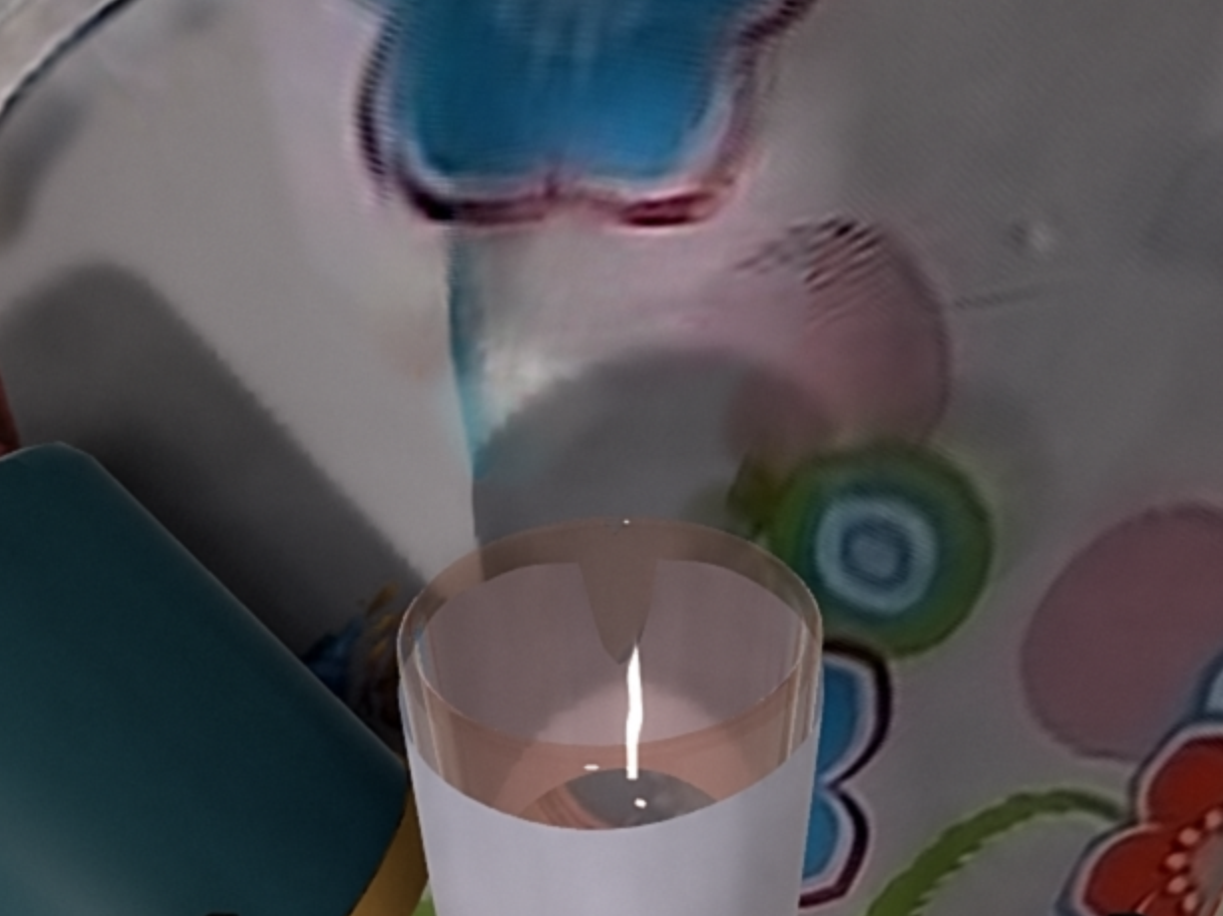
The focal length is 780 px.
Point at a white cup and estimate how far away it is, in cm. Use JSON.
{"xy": [559, 803], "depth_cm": 10.2}
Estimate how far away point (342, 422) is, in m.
0.159
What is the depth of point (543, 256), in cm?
15.0
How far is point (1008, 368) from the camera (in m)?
0.157
